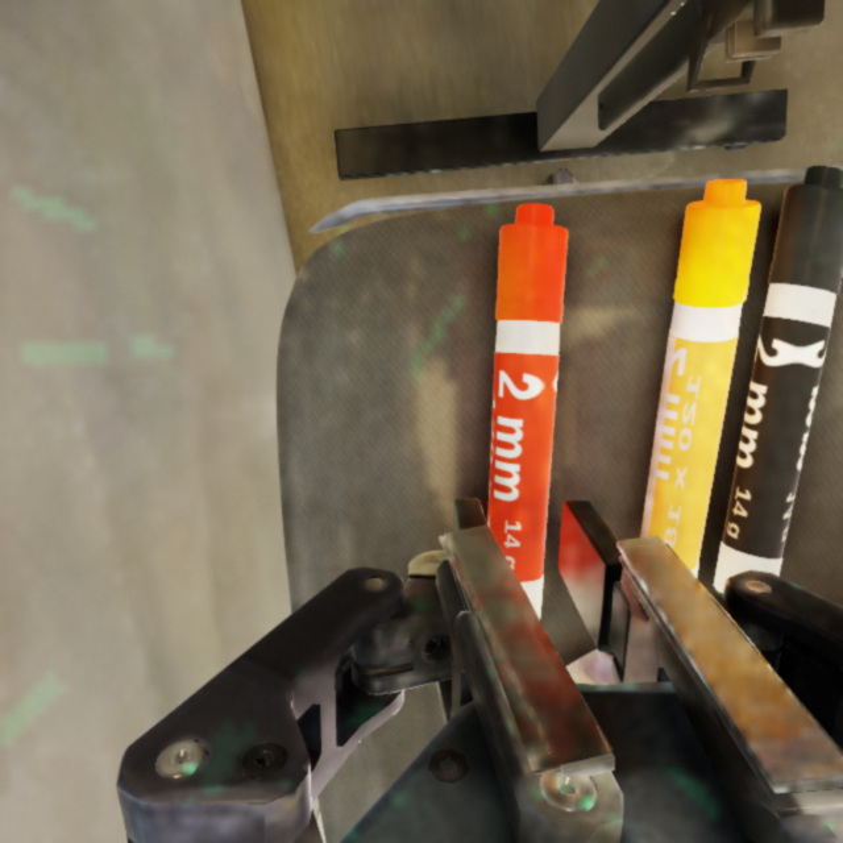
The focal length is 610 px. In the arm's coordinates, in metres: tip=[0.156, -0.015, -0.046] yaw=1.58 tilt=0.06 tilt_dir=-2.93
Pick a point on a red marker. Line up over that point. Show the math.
Red marker: pixel (518, 412)
Going straight down, the gripper lands at: (516, 521)
Error right in the picture ≈ -0.002 m
Error up in the picture ≈ 0.033 m
Picture right, in the arm's axes = (cos(yaw), sin(yaw)) = (cos(1.58), sin(1.58)) = (-0.009, 1.000)
Picture up, in the arm's axes = (-sin(yaw), cos(yaw)) = (-1.000, -0.009)
Move = error right × picture right + error up × picture up = -0.002 × (-0.009, 1.000) + 0.033 × (-1.000, -0.009) = (-0.033, -0.002) m
New position = tip + move = (0.156, -0.015) + (-0.033, -0.002) = (0.123, -0.017) m
Distance to move = √((-0.033)² + (-0.002)²) = 0.033 m
Lined up before moving (within 0.02 m)? 0.033 ≥ 0.02, so no
